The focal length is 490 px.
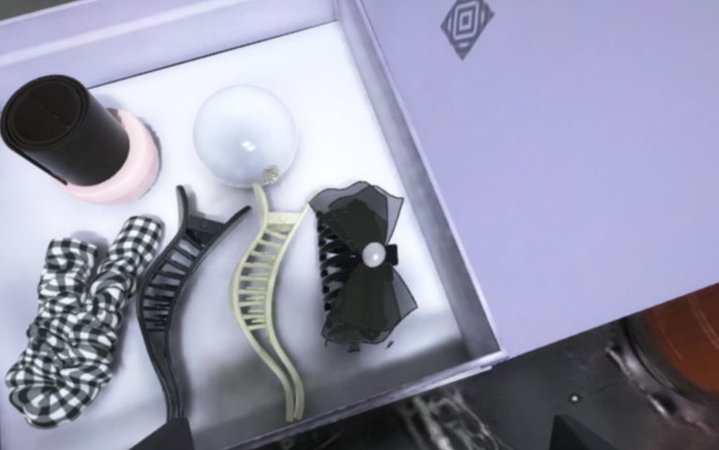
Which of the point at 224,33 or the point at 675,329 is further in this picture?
the point at 224,33

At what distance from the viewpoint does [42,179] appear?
272mm

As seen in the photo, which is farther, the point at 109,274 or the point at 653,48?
the point at 109,274

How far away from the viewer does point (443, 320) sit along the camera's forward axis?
234 millimetres

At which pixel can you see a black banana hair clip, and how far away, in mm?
(200,227), 233 mm

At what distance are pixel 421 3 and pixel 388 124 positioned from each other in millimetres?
65

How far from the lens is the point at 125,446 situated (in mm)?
221

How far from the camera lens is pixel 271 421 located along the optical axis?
0.727 feet

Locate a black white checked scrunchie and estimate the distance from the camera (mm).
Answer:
[78, 333], 213 mm

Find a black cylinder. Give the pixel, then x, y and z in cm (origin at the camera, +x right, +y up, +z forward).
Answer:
(38, 122), at (-14.8, 4.7, 22.5)

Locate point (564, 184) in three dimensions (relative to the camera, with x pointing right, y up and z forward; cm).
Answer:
(6.3, 1.2, 14.9)

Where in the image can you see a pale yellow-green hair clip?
[271, 225]

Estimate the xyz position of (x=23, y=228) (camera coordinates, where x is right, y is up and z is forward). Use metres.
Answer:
(-0.180, -0.002, 0.261)

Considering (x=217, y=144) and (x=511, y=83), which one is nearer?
(x=511, y=83)

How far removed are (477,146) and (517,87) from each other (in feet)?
0.08

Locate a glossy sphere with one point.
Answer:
(266, 144)

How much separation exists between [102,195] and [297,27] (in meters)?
0.15

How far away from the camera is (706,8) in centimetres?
11.4

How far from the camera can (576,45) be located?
0.466 feet

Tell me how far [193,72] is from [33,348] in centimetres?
17.2

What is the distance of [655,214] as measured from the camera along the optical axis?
0.13 m

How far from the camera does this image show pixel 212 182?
26.6cm

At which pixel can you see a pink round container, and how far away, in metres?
(139, 180), 0.247 metres
